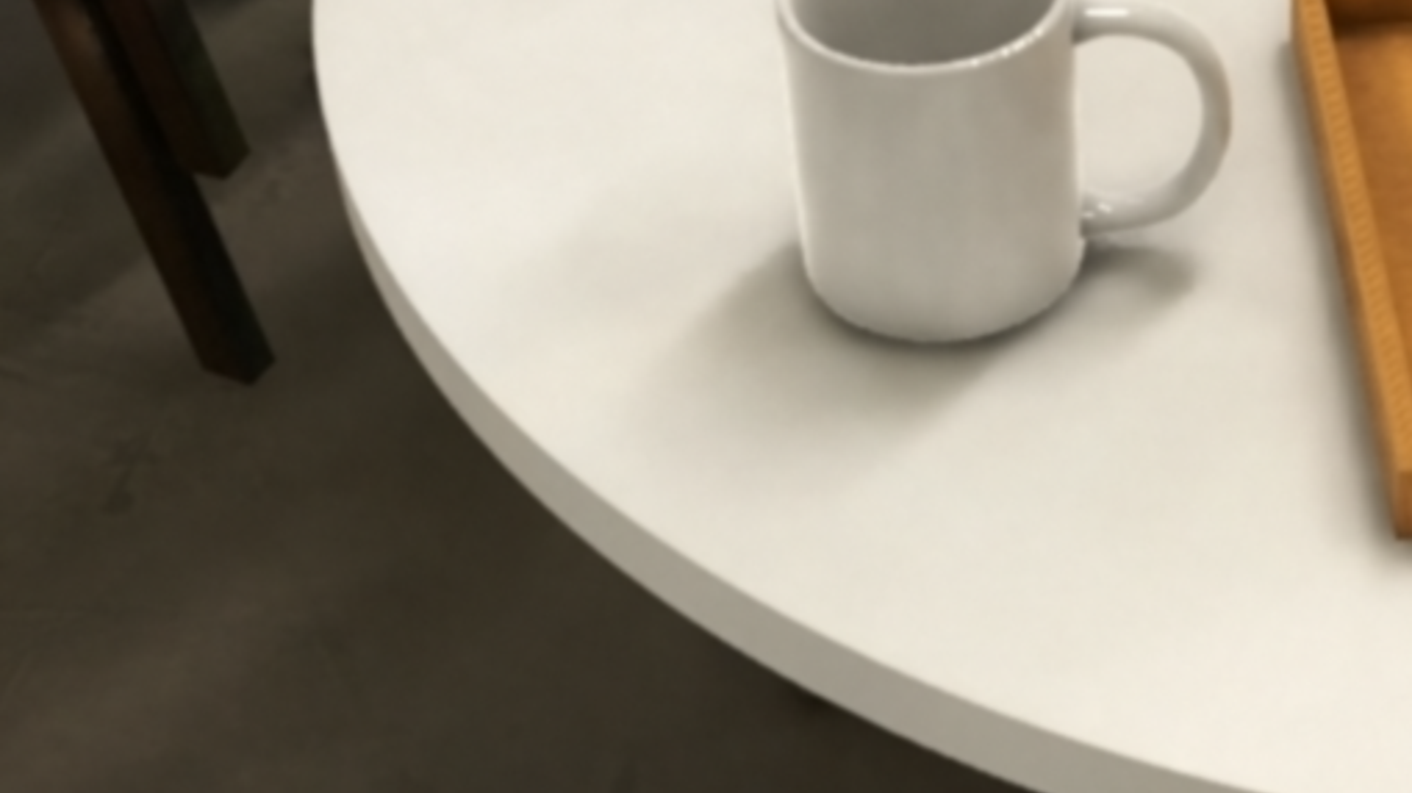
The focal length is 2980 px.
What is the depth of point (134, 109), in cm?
184.7
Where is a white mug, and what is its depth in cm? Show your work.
Pixel: (889, 56)
Edge pixels: (791, 140), (1230, 88)
Size in pixels = sqrt((1230 - 791)**2 + (140 - 88)**2) = 442 px
Real size ~ 12.3 cm
Distance = focal length * real size / size in pixels = 2980 * 12.3 / 442 = 82.9 cm
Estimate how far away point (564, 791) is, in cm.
169.0
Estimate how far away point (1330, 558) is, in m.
0.775
